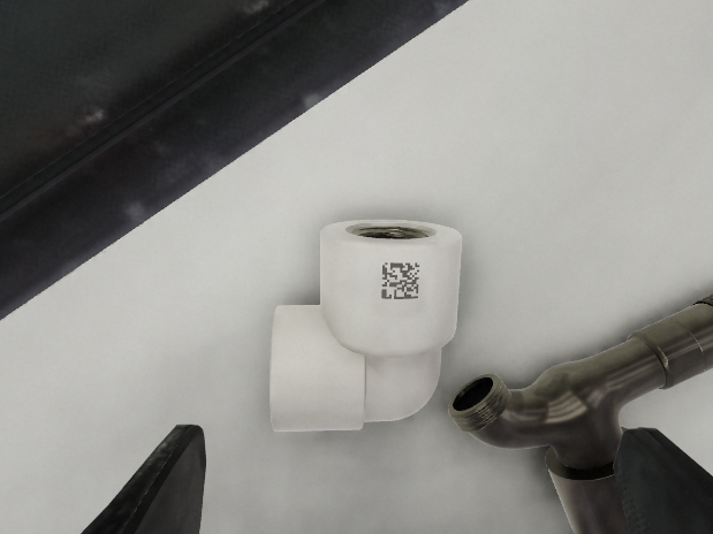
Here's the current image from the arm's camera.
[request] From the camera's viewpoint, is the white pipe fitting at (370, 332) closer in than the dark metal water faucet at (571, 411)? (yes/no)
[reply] yes
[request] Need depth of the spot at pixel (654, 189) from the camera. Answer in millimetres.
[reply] approx. 158 millimetres
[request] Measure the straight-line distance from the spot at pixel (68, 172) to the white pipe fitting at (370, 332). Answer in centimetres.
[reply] approx. 10.1 centimetres
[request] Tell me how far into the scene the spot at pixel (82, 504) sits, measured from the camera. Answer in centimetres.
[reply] approx. 15.8 centimetres
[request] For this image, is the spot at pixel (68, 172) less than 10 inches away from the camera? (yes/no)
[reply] yes
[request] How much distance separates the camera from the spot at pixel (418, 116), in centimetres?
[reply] approx. 14.6 centimetres
